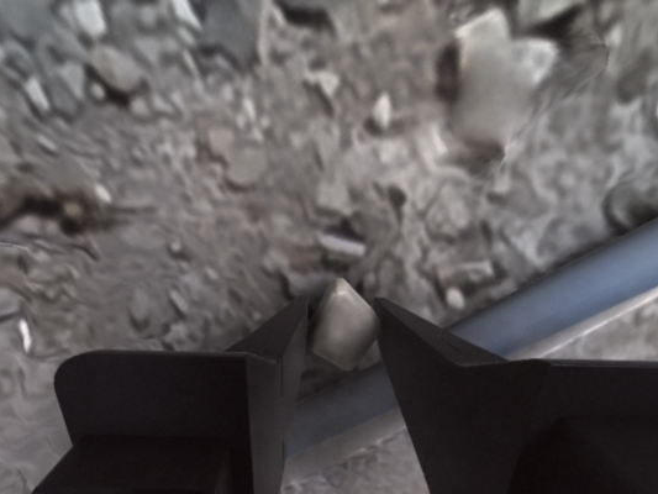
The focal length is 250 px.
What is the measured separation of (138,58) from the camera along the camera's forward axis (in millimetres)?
87

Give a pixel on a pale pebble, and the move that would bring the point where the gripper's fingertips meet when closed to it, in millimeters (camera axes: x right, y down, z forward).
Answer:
(338, 345), offset (1, 10, -15)

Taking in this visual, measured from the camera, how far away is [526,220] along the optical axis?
11.2cm

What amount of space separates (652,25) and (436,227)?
0.317 feet

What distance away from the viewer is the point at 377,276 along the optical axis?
0.377ft

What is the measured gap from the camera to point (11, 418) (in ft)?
0.40

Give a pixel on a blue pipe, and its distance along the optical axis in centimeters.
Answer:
[646, 252], 9.5 centimeters

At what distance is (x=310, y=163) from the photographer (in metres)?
0.10

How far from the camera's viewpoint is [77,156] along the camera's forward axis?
0.320ft

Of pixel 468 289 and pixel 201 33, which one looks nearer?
pixel 201 33

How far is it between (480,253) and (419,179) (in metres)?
0.04

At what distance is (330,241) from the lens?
4.35 inches

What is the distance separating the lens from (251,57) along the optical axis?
3.69 inches

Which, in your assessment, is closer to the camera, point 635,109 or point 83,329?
point 635,109

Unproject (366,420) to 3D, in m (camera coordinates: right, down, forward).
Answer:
(0.015, 0.075, 0.111)

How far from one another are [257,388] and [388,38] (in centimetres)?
11.9

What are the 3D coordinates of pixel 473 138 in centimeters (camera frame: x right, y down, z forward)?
(5.3, -4.0, 9.7)

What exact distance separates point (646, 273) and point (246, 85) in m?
0.16
